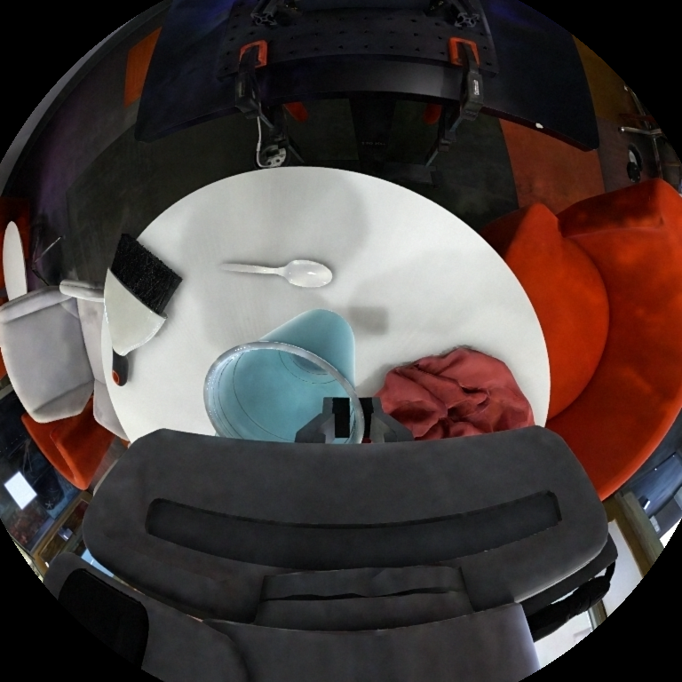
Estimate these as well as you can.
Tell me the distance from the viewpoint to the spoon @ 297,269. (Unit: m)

0.297

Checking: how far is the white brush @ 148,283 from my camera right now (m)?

0.302

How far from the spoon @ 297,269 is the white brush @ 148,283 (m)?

0.224

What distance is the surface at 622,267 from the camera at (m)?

0.386

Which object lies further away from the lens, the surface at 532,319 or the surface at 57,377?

surface at 57,377

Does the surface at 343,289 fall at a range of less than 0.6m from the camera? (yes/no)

yes

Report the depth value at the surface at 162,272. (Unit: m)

0.297

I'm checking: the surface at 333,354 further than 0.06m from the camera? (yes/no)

yes

